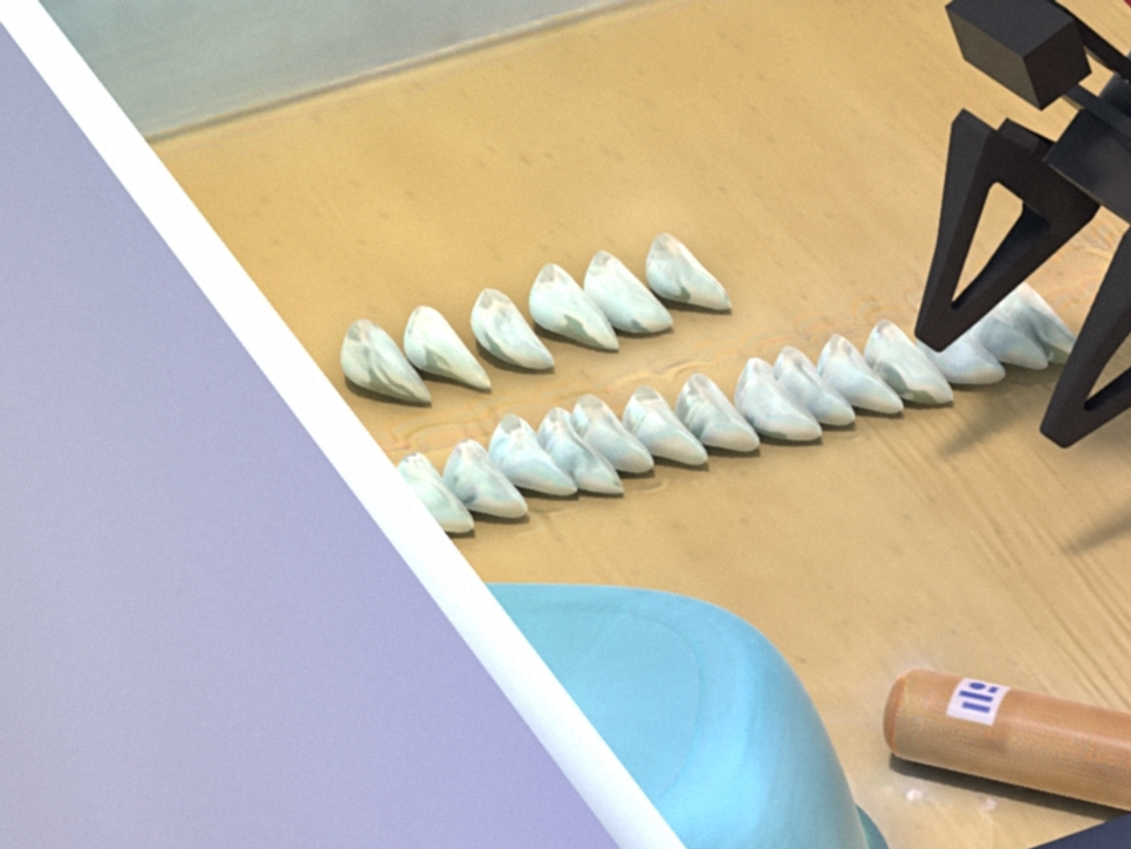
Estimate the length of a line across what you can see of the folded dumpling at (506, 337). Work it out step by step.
Physical size ≈ 3.1 cm
Edges: (478, 298), (529, 367)
Apparent size = √((529 − 478)² + (367 − 298)²) = 86 px
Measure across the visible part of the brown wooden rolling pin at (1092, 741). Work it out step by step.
Physical size ≈ 3.0 cm
Edges: (1080, 798), (1100, 706)
Apparent size = √((1100 − 1080)² + (798 − 706)²) = 94 px
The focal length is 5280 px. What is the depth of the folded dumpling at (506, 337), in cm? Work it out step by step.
Distance = focal length × physical size / apparent size = 5280 × 3.1 / 86 = 190.3 cm
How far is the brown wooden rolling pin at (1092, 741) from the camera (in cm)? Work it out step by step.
Distance = focal length × physical size / apparent size = 5280 × 3.0 / 94 = 168.5 cm
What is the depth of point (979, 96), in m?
2.034
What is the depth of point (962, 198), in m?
1.785
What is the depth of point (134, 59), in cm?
202.0
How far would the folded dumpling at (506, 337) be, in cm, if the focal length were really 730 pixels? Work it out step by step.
Distance = focal length × physical size / apparent size = 730 × 3.1 / 86 = 26.3 cm
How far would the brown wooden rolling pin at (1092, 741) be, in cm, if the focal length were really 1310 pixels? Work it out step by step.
Distance = focal length × physical size / apparent size = 1310 × 3.0 / 94 = 41.8 cm
